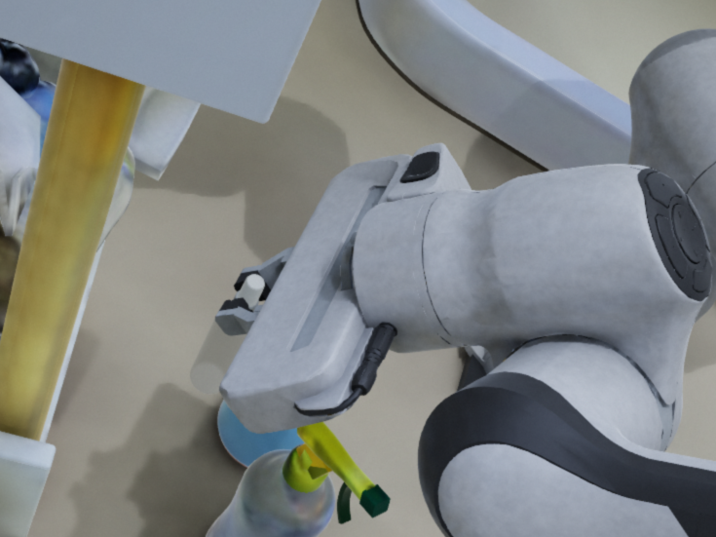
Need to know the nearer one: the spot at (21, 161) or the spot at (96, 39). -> the spot at (96, 39)
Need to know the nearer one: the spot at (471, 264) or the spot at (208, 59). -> the spot at (208, 59)
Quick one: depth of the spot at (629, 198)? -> 601 millimeters
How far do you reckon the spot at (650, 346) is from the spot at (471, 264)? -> 100 millimeters
